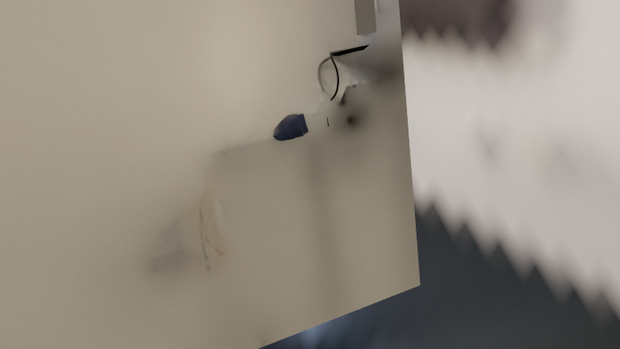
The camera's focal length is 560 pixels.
point x=294, y=115 observed depth:
1.81 m
distance from camera to point x=276, y=130:
1.80 m
point x=295, y=123 depth:
1.80 m
point x=307, y=130 distance to camera:
1.85 m
point-to-point distance point x=307, y=130–point x=286, y=132:
0.09 m
